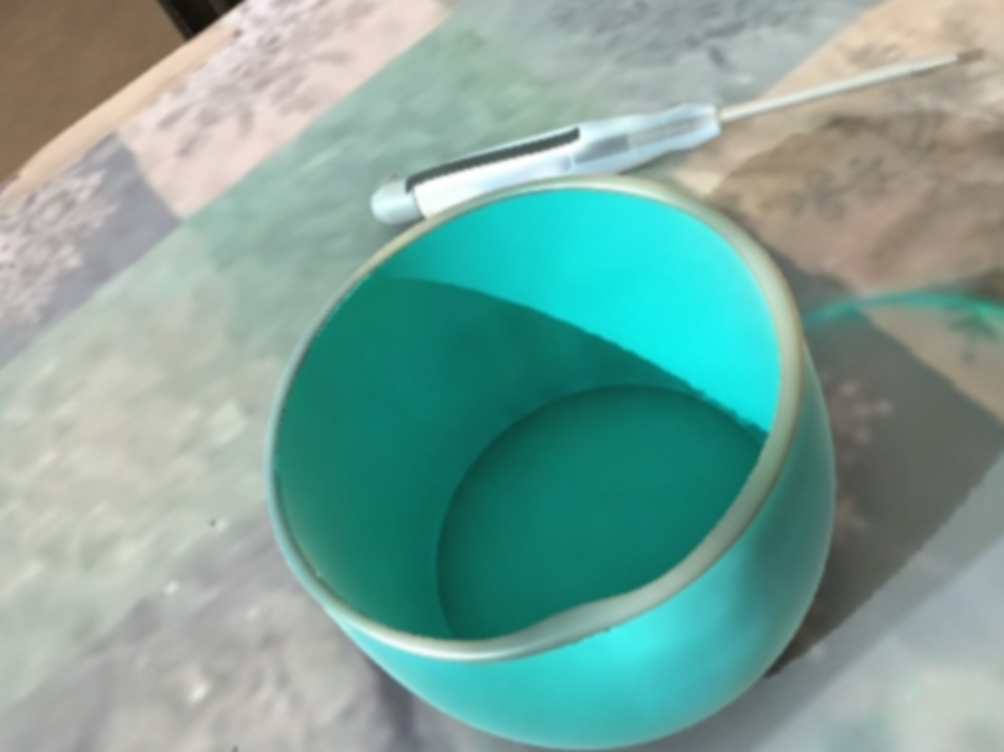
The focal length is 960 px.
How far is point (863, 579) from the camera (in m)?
0.146
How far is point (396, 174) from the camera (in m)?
0.237
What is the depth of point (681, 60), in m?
0.221
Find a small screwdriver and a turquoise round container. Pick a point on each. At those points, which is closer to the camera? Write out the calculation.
Small screwdriver: pixel (554, 148), depth ≈ 20.3 cm
Turquoise round container: pixel (518, 440), depth ≈ 17.8 cm
Depths: 17.8 < 20.3
Closer: turquoise round container
